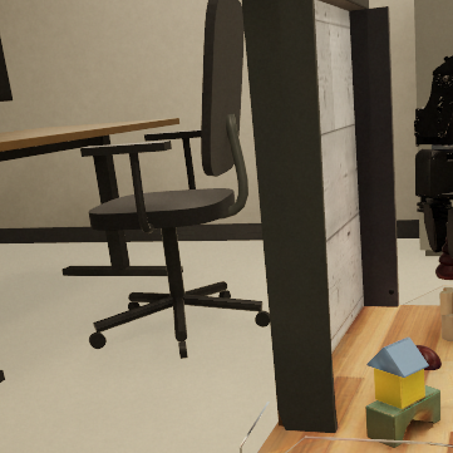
width of the blue triangular roof block @ (399, 353) in scene (cm): 3.6
viewer distance to the blue triangular roof block @ (399, 353) (cm): 53.0
the blue triangular roof block @ (399, 353) to the yellow block @ (389, 385) dist (cm): 2.8
